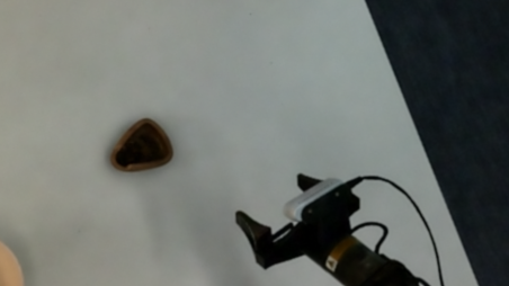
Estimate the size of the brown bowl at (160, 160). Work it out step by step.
Real span ≈ 8.9 cm
Opposite edges: (122, 171), (163, 130)
Span in pixels = √((163 - 122)² + (171 - 130)²) = 58 px
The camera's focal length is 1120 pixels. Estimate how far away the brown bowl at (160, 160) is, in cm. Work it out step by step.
Distance from the camera = focal length · real span / span in pixels = 1120 · 8.9 / 58 = 171.9 cm
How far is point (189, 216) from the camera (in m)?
1.660
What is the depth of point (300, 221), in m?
1.373
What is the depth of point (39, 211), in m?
1.544
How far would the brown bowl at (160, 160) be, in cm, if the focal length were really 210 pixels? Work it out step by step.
Distance from the camera = focal length · real span / span in pixels = 210 · 8.9 / 58 = 32.2 cm
